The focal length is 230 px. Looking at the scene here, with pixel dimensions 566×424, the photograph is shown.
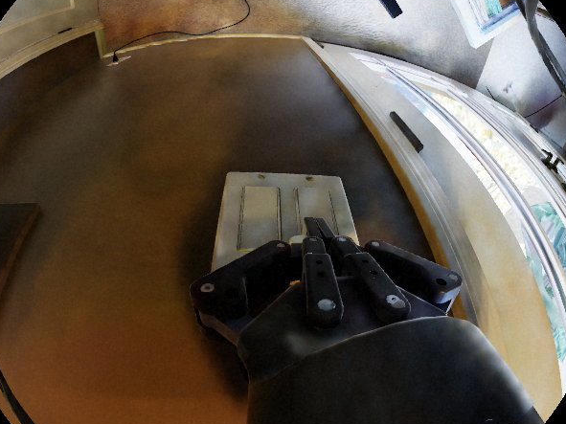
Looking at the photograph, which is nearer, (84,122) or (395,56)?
(84,122)

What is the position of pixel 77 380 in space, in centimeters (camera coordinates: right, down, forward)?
(-14.4, 11.8, 8.6)

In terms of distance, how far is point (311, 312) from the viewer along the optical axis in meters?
0.069

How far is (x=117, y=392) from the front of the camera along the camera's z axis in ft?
0.297

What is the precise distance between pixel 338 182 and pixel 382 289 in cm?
15.7

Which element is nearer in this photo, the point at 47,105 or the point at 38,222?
the point at 38,222

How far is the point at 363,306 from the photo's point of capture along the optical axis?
7.9 centimetres

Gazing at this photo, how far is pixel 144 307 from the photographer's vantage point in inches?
5.28

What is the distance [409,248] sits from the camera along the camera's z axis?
0.615 feet

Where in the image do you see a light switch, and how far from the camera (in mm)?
(260, 223), 183 mm

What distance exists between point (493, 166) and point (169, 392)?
0.619 metres

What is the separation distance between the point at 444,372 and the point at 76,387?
0.204 meters

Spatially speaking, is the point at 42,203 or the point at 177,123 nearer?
the point at 42,203

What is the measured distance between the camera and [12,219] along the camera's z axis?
14.5 centimetres

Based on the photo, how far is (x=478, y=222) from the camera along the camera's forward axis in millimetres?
223

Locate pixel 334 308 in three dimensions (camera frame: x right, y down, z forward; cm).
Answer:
(1.7, 3.1, 7.0)

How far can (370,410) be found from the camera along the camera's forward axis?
2.5cm

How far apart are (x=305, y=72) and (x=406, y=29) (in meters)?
0.999
